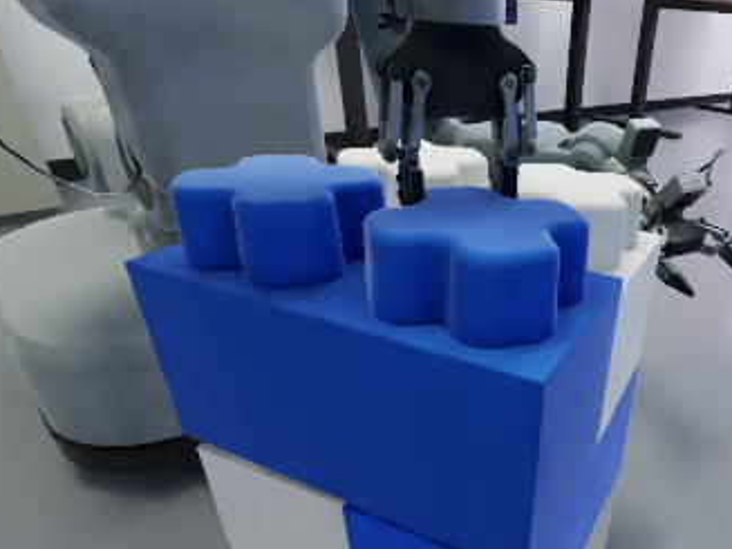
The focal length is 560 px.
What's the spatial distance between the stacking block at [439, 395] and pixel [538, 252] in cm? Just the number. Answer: 9.9
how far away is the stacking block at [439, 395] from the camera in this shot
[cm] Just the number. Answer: 31.5
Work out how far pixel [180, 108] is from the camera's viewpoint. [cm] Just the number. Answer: 72.1
